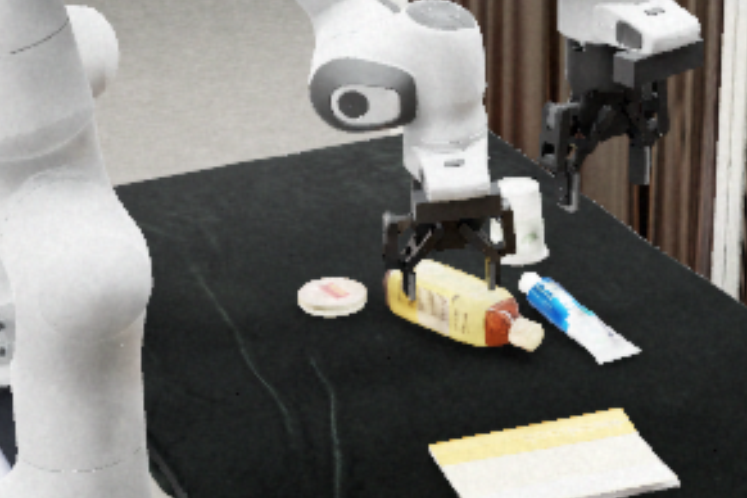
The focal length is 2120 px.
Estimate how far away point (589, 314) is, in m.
2.404
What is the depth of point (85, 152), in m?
1.798
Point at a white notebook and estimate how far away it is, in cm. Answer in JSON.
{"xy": [517, 476], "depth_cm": 209.0}
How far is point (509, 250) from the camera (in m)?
2.279
